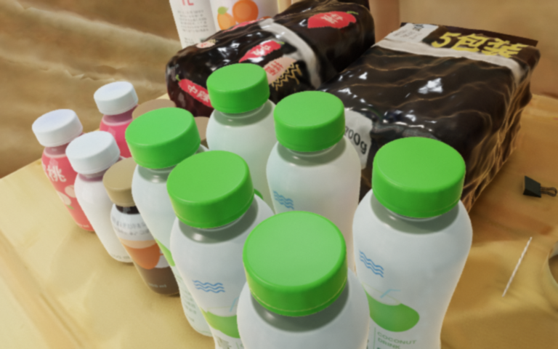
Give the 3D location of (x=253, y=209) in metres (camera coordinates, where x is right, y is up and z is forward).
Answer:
(-0.013, -0.018, 0.218)

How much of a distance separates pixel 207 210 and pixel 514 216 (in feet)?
1.089

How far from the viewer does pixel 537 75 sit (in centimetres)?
56.6

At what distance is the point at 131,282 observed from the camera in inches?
15.46

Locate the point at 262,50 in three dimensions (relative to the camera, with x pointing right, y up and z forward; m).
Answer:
(-0.014, 0.110, 0.375)

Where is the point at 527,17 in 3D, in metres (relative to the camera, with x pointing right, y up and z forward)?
(0.312, 0.197, 0.532)

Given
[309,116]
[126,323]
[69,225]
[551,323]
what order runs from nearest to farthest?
[309,116], [551,323], [126,323], [69,225]

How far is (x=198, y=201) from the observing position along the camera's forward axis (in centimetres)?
19.0

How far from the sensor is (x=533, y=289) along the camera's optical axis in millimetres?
341

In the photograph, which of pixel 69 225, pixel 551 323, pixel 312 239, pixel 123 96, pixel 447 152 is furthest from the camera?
pixel 69 225

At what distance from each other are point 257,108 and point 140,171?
8.6 centimetres

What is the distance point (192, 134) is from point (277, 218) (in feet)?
0.300

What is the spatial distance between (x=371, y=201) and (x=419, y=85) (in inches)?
7.28

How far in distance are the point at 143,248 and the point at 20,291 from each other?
0.164 meters

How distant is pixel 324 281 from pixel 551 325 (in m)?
0.262

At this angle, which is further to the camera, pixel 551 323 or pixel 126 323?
pixel 126 323

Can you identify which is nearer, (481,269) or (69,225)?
(481,269)

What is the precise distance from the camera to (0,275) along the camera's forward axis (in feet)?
1.371

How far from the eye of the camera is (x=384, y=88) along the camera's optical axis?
361mm

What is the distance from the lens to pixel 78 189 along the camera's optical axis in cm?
35.7

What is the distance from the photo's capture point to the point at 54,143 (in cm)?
38.1

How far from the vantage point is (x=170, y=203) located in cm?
24.6

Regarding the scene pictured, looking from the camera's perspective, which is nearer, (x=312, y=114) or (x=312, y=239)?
(x=312, y=239)
